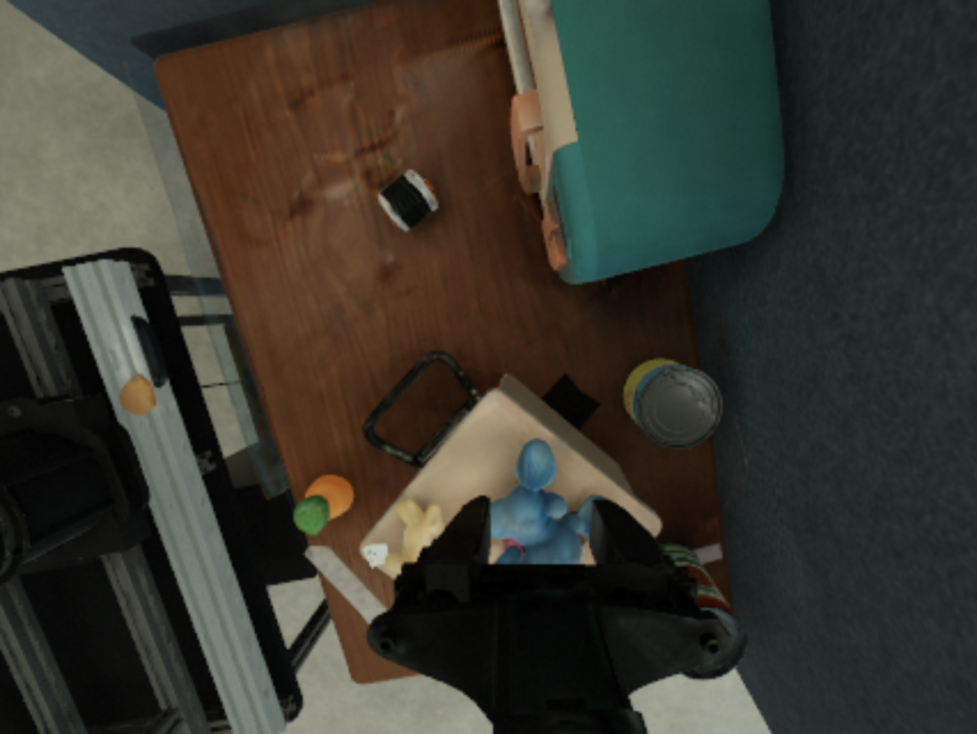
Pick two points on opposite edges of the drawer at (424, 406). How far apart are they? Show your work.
Actual span ≈ 9.4 cm
Edge pixels: (385, 453), (460, 365)
Span in pixels = √((460 - 385)² + (453 - 365)²) = 116 px
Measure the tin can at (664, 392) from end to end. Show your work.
Actual span ≈ 7.8 cm
Edge pixels: (637, 365), (708, 435)
Span in pixels = √((708 - 637)² + (435 - 365)²) = 100 px
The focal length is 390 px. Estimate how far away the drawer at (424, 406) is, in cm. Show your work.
Depth = focal length · actual span / span in pixels = 390 · 9.4 / 116 = 31.6 cm
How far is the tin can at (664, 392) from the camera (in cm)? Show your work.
Depth = focal length · actual span / span in pixels = 390 · 7.8 / 100 = 30.4 cm
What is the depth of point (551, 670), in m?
0.085
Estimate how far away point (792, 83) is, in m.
0.177
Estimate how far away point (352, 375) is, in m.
0.342
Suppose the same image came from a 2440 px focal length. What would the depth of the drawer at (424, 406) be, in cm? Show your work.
Depth = focal length · actual span / span in pixels = 2440 · 9.4 / 116 = 197.7 cm
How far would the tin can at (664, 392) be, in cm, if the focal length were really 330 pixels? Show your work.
Depth = focal length · actual span / span in pixels = 330 · 7.8 / 100 = 25.7 cm
